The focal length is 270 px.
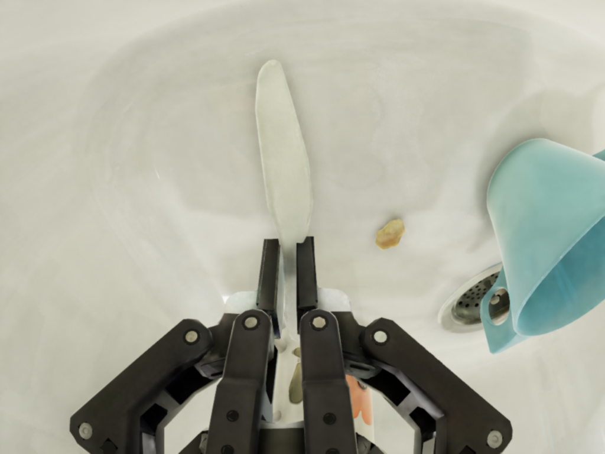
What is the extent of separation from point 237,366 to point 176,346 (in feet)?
0.07

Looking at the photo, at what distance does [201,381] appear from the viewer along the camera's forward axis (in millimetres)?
82

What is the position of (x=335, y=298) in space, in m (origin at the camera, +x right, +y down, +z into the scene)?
(0.012, 0.025, 0.092)

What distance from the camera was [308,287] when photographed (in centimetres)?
9.3

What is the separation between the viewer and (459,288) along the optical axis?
187mm

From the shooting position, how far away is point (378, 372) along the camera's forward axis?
0.271ft

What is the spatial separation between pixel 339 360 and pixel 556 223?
0.09 m

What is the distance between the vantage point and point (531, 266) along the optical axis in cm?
7.4

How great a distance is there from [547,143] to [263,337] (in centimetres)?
15.2

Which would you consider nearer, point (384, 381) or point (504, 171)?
point (384, 381)

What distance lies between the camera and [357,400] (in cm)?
16.5

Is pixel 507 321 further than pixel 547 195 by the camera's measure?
Yes

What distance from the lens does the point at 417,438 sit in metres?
0.07

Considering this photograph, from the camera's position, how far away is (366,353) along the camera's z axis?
72mm

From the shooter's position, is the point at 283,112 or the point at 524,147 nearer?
the point at 283,112

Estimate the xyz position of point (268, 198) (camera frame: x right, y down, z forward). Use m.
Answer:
(-0.012, -0.010, 0.096)
